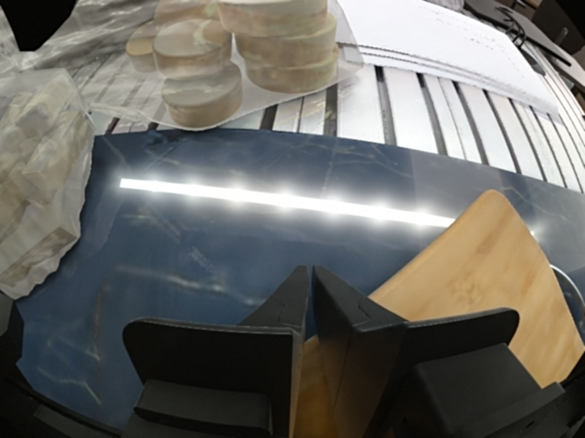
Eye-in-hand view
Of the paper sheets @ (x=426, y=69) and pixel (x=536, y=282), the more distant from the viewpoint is the paper sheets @ (x=426, y=69).
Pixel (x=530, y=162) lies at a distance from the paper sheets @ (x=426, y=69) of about 12.7 centimeters.
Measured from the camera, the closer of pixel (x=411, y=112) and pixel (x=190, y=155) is pixel (x=190, y=155).
